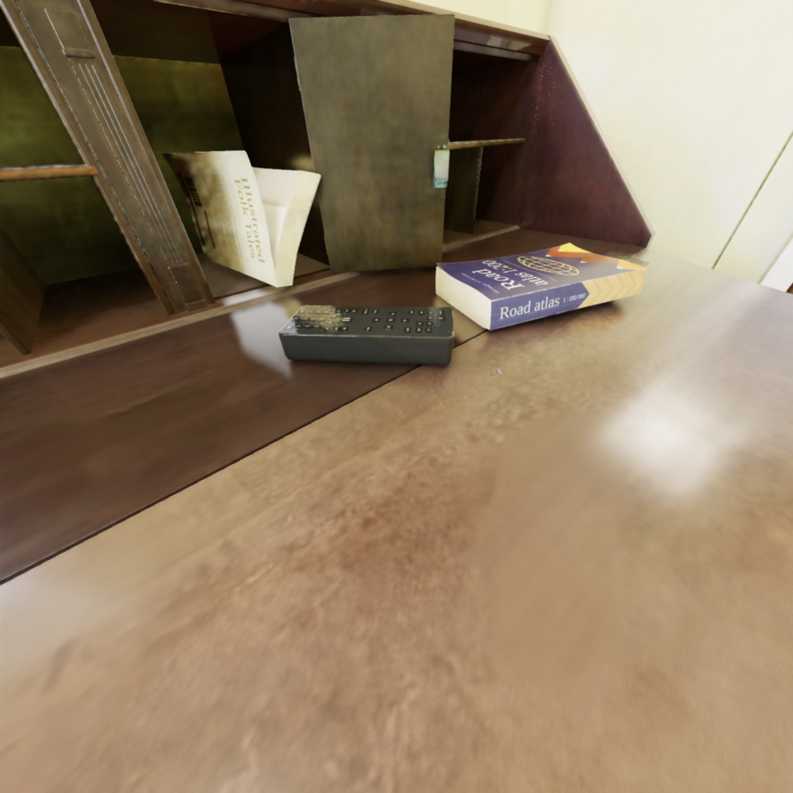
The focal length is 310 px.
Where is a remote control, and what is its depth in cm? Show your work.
Pixel: (342, 341)
Endpoints: (278, 332), (453, 336)
Size in pixels = sqrt((453 - 278)^2 + (336 - 332)^2) = 175 px
True size: about 13.5 cm
Distance from the camera = focal length * true size / size in pixels = 310 * 13.5 / 175 = 23.9 cm
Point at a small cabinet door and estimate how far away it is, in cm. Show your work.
Pixel: (384, 197)
Endpoints: (309, 145), (449, 142)
Size in pixels = sqrt((449 - 309)^2 + (145 - 142)^2) = 140 px
True size: about 15.3 cm
Distance from the camera = focal length * true size / size in pixels = 310 * 15.3 / 140 = 33.9 cm
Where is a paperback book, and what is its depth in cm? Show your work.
Pixel: (552, 276)
Endpoints: (444, 300), (646, 268)
Size in pixels = sqrt((646 - 444)^2 + (300 - 268)^2) = 205 px
True size: about 20.8 cm
Distance from the camera = focal length * true size / size in pixels = 310 * 20.8 / 205 = 31.5 cm
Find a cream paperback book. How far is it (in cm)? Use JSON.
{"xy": [230, 209], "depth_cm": 36.1}
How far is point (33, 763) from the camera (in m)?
0.097
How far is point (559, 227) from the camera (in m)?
0.552
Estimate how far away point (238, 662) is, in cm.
11.6
